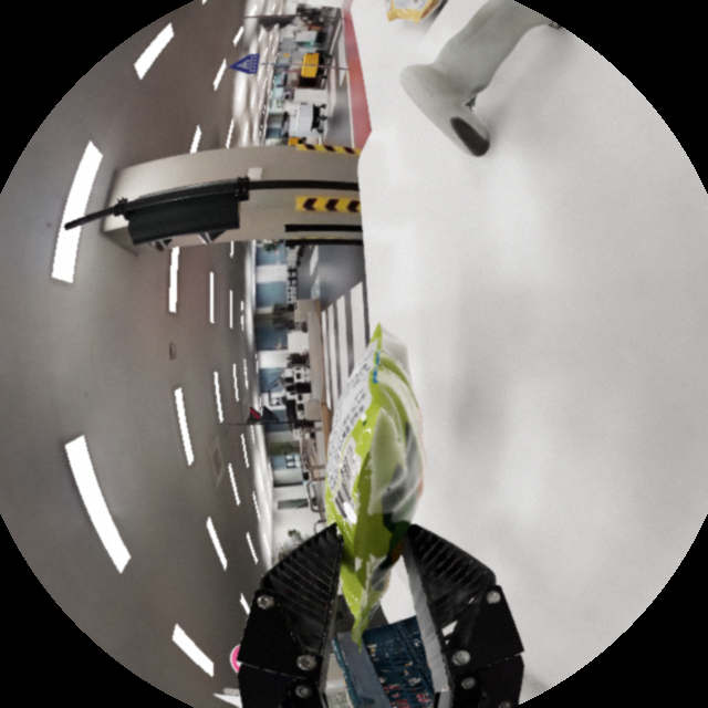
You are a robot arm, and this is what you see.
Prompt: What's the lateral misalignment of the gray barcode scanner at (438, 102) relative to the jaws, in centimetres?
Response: right: 5.0 cm

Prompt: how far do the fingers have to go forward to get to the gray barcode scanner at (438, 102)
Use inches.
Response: 3.4 in

